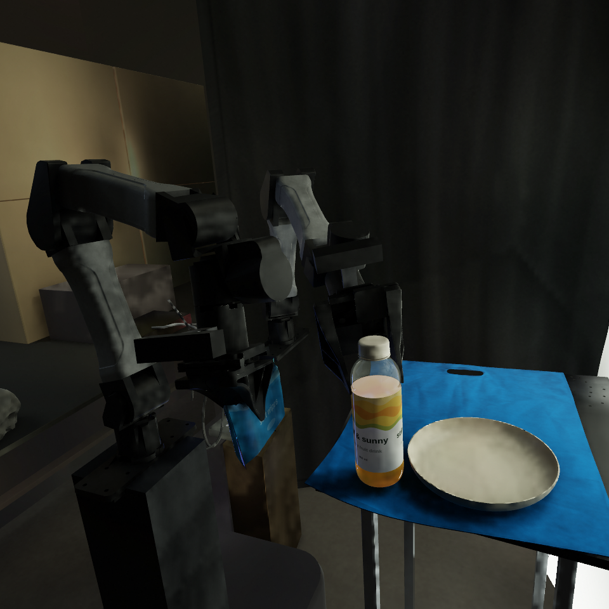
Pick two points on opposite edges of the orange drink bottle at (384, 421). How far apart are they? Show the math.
Actual size: about 6.4 cm
Endpoints: (352, 423), (402, 421)
Size in the image = sqrt((402 - 352)^2 + (423 - 421)^2) = 50 px
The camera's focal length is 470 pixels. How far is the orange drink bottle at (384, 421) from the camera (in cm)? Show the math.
Distance from the camera = focal length * actual size / size in the image = 470 * 6.4 / 50 = 60.2 cm
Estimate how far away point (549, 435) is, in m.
0.734
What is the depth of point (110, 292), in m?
0.669
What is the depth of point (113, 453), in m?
0.754
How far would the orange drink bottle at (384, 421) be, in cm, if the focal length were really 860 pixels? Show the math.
Distance from the camera = focal length * actual size / size in the image = 860 * 6.4 / 50 = 110.1 cm
